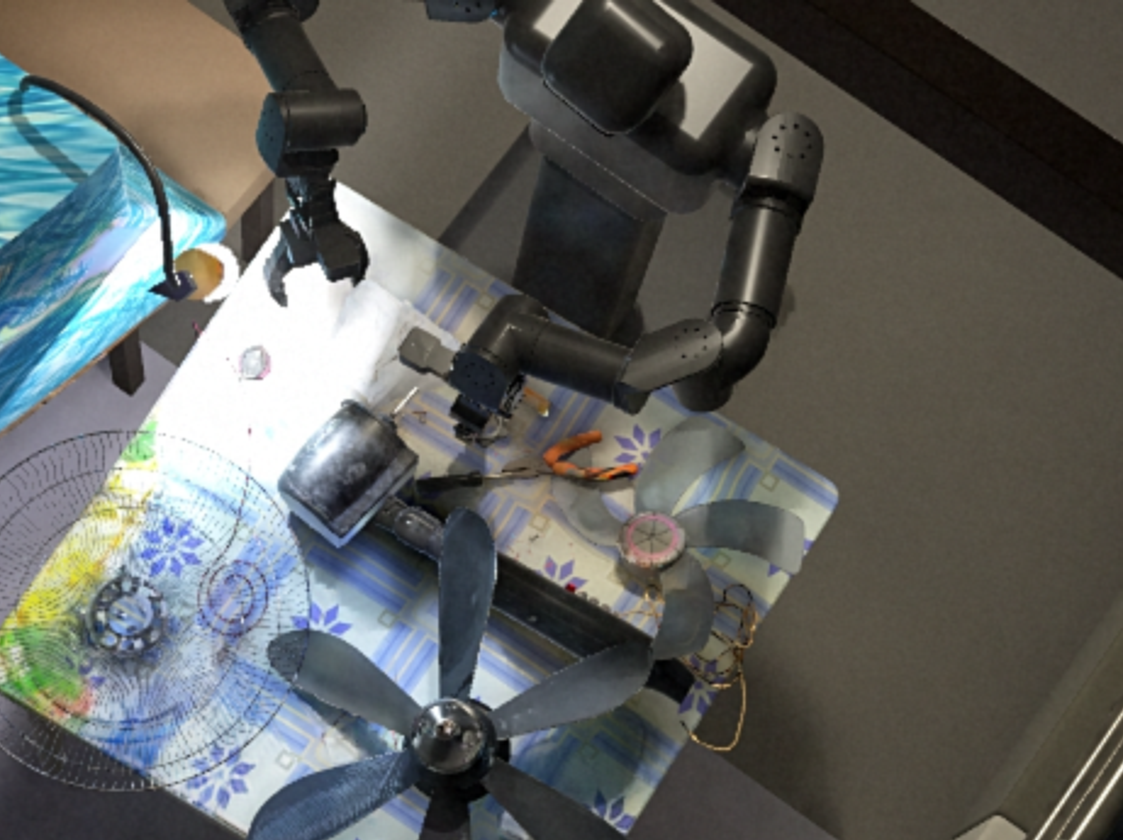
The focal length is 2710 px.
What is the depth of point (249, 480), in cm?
381.7
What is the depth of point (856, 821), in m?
4.471
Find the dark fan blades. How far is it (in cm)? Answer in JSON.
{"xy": [456, 758], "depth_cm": 355.4}
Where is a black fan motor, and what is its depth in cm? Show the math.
Location: (330, 493)
Endpoints: (326, 421), (396, 489)
Size in the image = √((396 - 326)² + (489 - 421)²) = 98 px
Real size ≈ 13.4 cm
Distance = focal length · real size / size in the image = 2710 · 13.4 / 98 = 370.6 cm
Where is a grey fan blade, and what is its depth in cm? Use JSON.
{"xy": [707, 446], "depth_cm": 385.0}
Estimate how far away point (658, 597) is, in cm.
379.8
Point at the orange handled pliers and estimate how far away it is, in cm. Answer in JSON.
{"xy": [529, 471], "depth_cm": 382.8}
